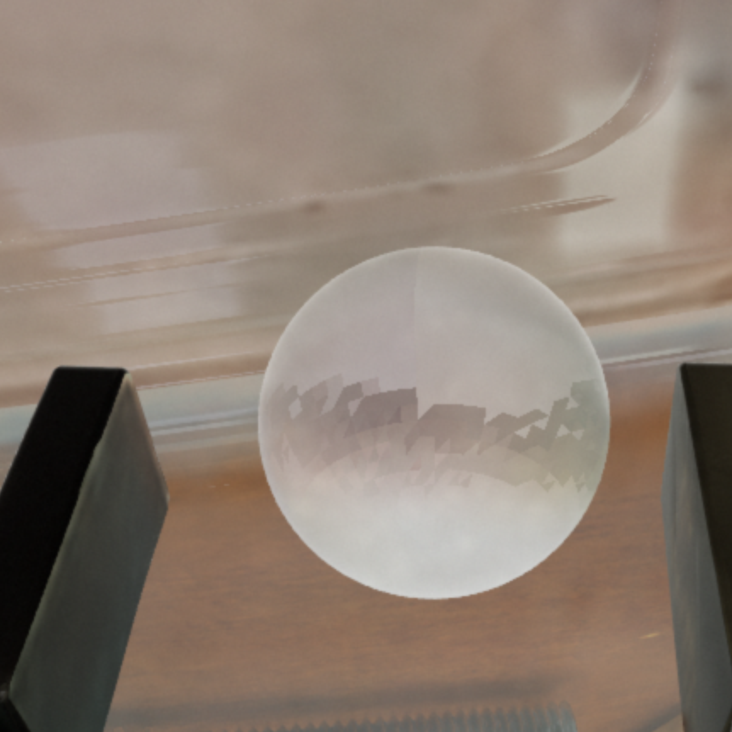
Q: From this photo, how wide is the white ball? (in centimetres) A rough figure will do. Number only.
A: 3
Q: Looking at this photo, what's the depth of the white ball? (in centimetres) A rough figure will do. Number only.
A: 10
